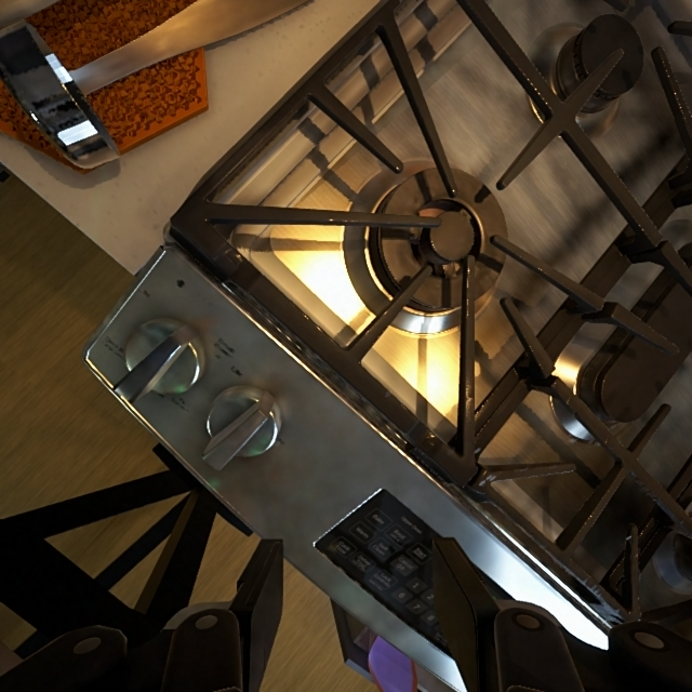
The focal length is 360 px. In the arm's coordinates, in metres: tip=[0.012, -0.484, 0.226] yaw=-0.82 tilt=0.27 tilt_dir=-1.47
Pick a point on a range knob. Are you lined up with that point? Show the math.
Range knob: at (254, 416)
Spot straight below the gripper: (307, 431)
Offset right in the picture ≈ -0.036 m
Offset up in the picture ≈ 0.020 m
Picture right, in the arm's axes = (cos(yaw), sin(yaw)) = (cos(-0.82), sin(-0.82)) = (0.682, -0.731)
Picture up, in the arm's axes = (-sin(yaw), cos(yaw)) = (0.731, 0.682)
Move = offset right * picture right + offset up * picture up = -0.036 * (0.682, -0.731) + 0.020 * (0.731, 0.682) = (-0.010, 0.040) m
New position = tip + move = (0.012, -0.484) + (-0.010, 0.040) = (0.002, -0.444) m
Length of the move = sqrt((-0.010)^2 + 0.040^2) = 0.041 m
Lined up (within 0.02 m)? 0.041 >= 0.02, so no
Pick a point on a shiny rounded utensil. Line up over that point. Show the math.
Shiny rounded utensil: at (26, 78)
Spot straight below the gripper: (307, 431)
Offset right in the picture ≈ -0.140 m
Offset up in the picture ≈ 0.198 m
Picture right, in the arm's axes = (cos(yaw), sin(yaw)) = (cos(-0.82), sin(-0.82)) = (0.682, -0.731)
Picture up, in the arm's axes = (-sin(yaw), cos(yaw)) = (0.731, 0.682)
Move = offset right * picture right + offset up * picture up = -0.140 * (0.682, -0.731) + 0.198 * (0.731, 0.682) = (0.049, 0.237) m
New position = tip + move = (0.012, -0.484) + (0.049, 0.237) = (0.061, -0.247) m
Length of the move = sqrt(0.049^2 + 0.237^2) = 0.242 m
Already lined up (within 0.02 m)? 0.242 >= 0.02, so no
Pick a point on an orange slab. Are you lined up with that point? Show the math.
Orange slab: at (132, 106)
Spot straight below the gripper: (307, 431)
Offset right in the picture ≈ -0.115 m
Offset up in the picture ≈ 0.227 m
Picture right, in the arm's axes = (cos(yaw), sin(yaw)) = (cos(-0.82), sin(-0.82)) = (0.682, -0.731)
Picture up, in the arm's axes = (-sin(yaw), cos(yaw)) = (0.731, 0.682)
Move = offset right * picture right + offset up * picture up = -0.115 * (0.682, -0.731) + 0.227 * (0.731, 0.682) = (0.088, 0.239) m
New position = tip + move = (0.012, -0.484) + (0.088, 0.239) = (0.100, -0.245) m
Length of the move = sqrt(0.088^2 + 0.239^2) = 0.255 m
Lined up (within 0.02 m)? 0.255 >= 0.02, so no
